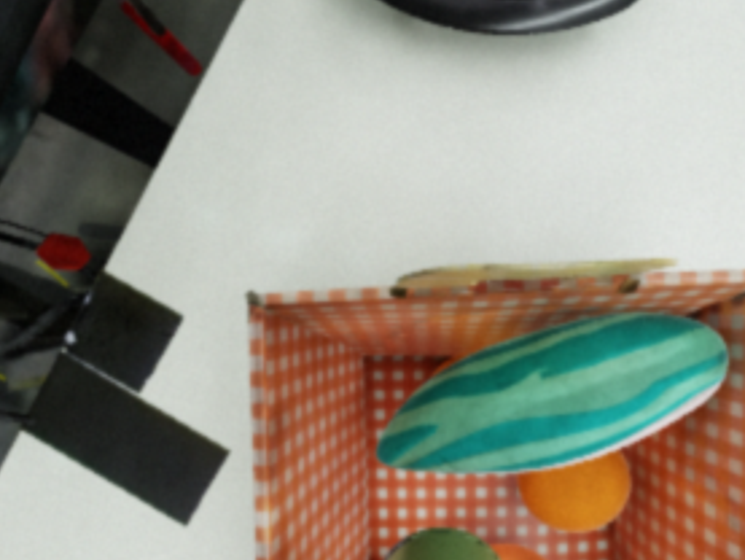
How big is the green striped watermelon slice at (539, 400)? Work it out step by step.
Physical span ≈ 12.6 cm
Opposite edges: (379, 440), (728, 353)
Apparent span = √((728 − 379)² + (440 − 353)²) = 360 px
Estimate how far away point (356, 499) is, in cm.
24.3
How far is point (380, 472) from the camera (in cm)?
25.3
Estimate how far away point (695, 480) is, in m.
0.19
